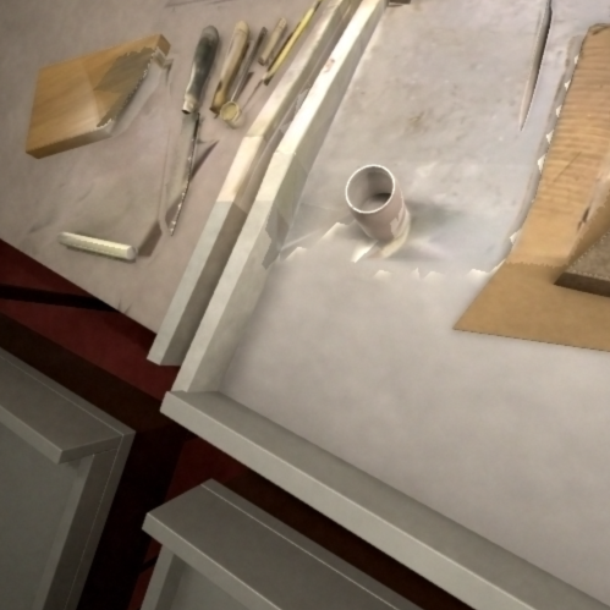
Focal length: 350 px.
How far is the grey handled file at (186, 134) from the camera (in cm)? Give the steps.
Actual size: about 30.1 cm
Opposite edges: (167, 228), (210, 25)
Size in pixels = sqrt((210 - 167)^2 + (228 - 25)^2) = 208 px
Distance from the camera = focal length * actual size / size in pixels = 350 * 30.1 / 208 = 50.6 cm
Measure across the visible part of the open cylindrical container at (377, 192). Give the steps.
Actual size: about 5.4 cm
Opposite edges: (348, 209), (402, 196)
Size in pixels = sqrt((402 - 348)^2 + (209 - 196)^2) = 56 px
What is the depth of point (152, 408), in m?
0.666
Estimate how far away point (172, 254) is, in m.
0.529
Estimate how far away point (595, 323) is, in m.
0.335
